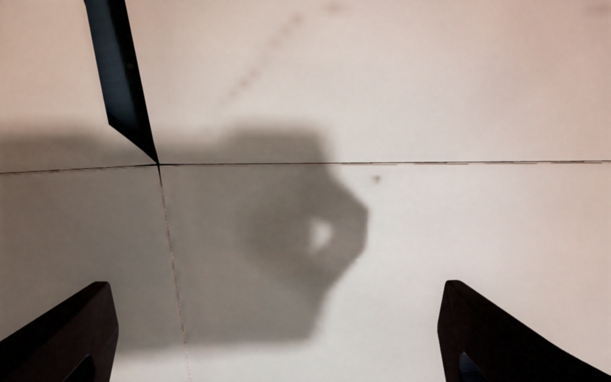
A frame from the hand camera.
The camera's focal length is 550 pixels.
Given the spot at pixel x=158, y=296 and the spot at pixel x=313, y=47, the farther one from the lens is the spot at pixel x=158, y=296.
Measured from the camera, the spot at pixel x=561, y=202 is 14.1 cm away.
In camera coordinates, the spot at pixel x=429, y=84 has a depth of 12.1 cm.
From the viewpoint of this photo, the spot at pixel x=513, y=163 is 13.6 cm away.
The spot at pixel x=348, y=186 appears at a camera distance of 13.8 cm.
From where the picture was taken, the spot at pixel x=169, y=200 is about 13.9 cm away.
